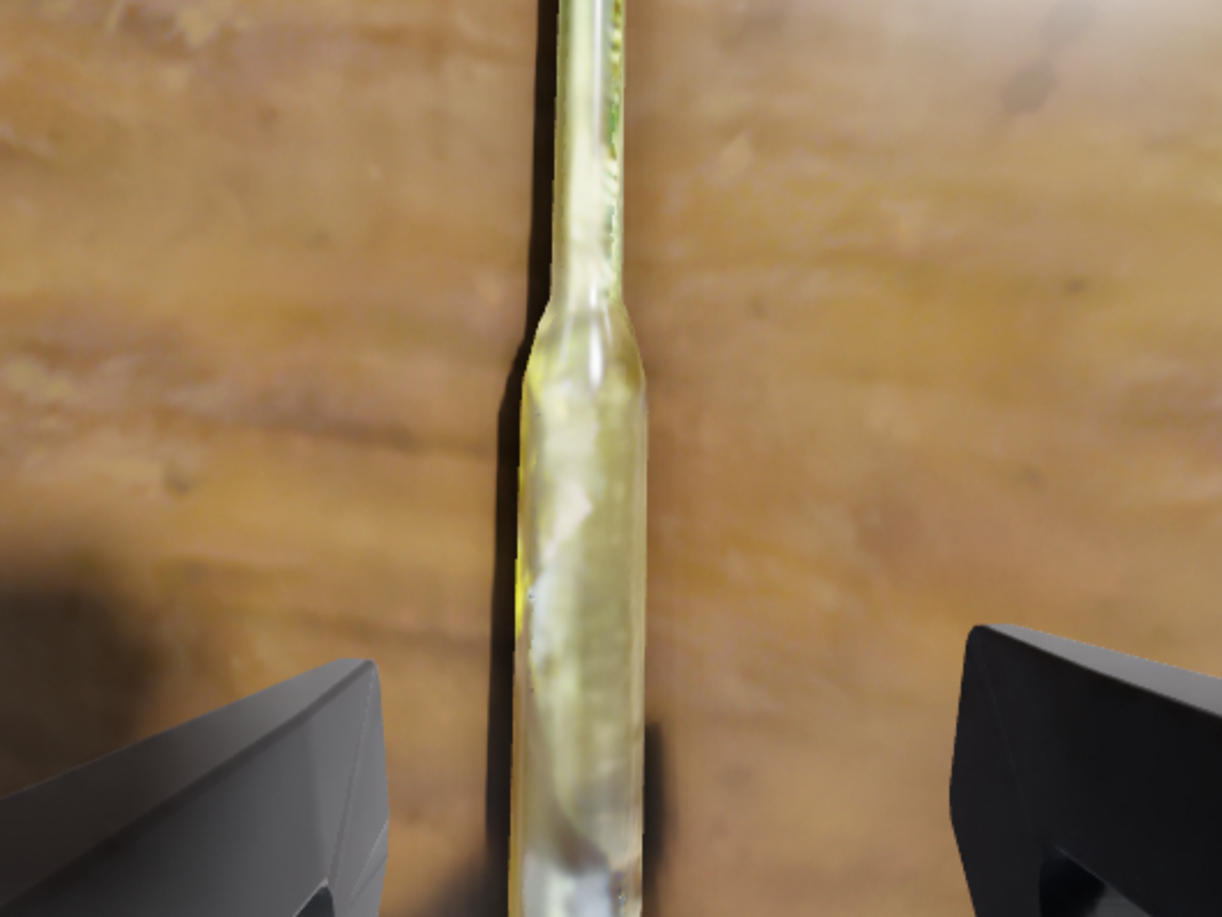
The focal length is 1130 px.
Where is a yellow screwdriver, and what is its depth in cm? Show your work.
Position in the image: (592, 904)
Edge pixels: (520, 411), (646, 411)
Span in pixels = 646 − 520 = 126 px
Actual span ≈ 1.2 cm
Distance from the camera = focal length × actual span ÷ span in pixels = 1130 × 1.2 ÷ 126 = 10.8 cm
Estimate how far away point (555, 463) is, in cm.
10.4
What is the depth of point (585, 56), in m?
0.103
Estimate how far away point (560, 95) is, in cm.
10.5
